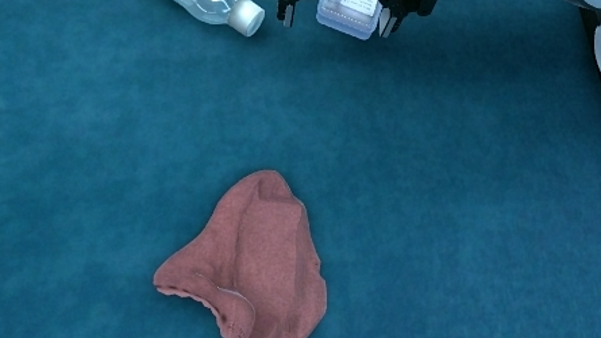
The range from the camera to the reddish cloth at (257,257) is 51.3 cm.
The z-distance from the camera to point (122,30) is 57.3 cm.
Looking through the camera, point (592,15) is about 61.7 cm away.
